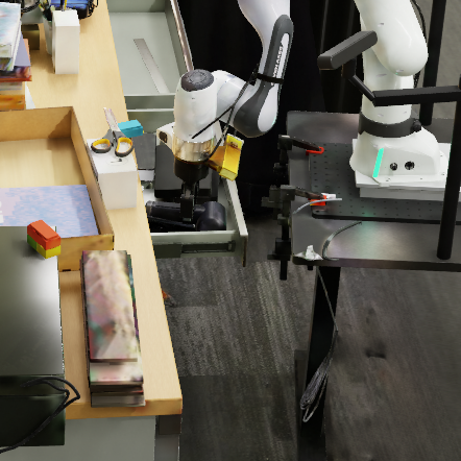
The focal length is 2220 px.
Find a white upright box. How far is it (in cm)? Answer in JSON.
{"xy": [67, 41], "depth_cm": 495.1}
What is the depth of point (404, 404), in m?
5.65
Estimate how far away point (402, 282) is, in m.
6.11
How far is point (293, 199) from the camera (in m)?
4.94
